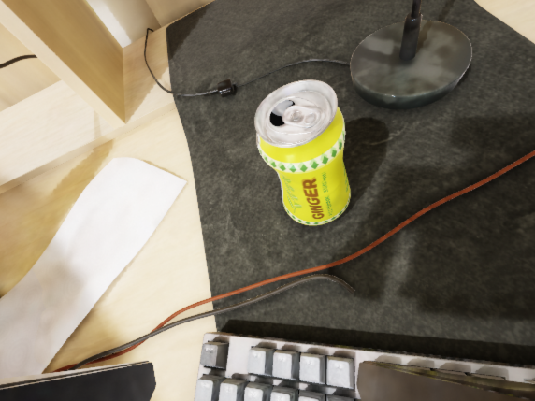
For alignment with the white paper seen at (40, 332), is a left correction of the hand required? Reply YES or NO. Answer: YES
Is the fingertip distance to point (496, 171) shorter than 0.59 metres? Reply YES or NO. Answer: YES
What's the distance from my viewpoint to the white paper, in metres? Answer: ~0.298 metres
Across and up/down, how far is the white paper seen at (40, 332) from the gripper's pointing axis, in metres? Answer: left 0.253 metres; down 0.129 metres
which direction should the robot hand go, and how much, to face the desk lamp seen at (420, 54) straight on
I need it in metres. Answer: right 0.169 metres; up 0.166 metres
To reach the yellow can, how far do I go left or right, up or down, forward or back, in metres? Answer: right 0.030 metres; up 0.078 metres; forward 0.092 metres
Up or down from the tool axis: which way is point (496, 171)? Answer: up
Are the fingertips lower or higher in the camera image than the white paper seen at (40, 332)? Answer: lower
